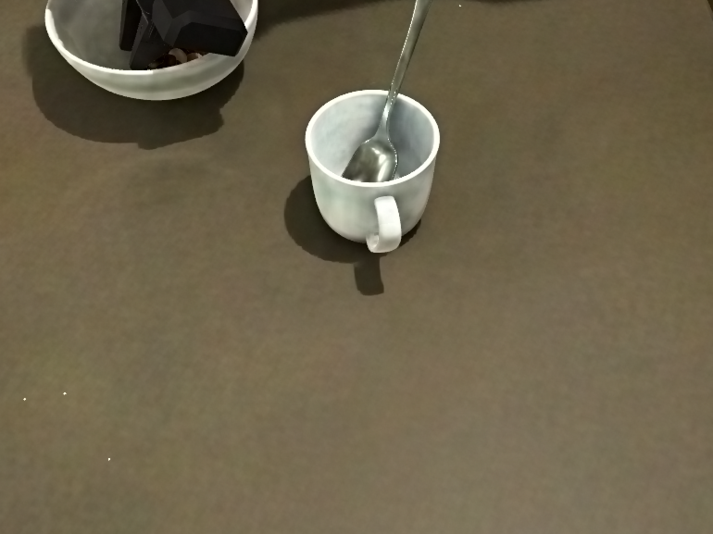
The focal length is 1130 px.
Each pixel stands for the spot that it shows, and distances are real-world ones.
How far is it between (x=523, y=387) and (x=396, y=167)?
0.583ft

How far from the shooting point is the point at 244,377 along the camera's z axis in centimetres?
73.1

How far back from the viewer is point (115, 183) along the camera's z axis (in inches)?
33.09

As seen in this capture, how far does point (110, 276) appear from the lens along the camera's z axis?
785mm

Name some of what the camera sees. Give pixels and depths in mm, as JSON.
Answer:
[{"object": "spoon", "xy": [384, 159], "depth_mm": 798}]

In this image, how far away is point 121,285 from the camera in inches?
30.68

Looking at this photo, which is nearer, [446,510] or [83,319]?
[446,510]

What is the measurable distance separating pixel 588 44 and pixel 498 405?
35.7 centimetres

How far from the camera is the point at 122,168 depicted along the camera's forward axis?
850 millimetres

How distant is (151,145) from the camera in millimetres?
865

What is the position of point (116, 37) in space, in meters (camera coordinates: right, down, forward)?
(-0.198, -0.189, 0.915)

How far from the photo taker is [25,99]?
2.953 ft

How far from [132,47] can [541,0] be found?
35.0 cm

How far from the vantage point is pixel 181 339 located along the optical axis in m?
0.75

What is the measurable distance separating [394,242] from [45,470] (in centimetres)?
26.4

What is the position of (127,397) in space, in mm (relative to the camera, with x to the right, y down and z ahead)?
(-148, 85, 722)

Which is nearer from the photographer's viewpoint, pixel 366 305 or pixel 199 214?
pixel 366 305

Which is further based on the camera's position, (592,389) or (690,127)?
(690,127)
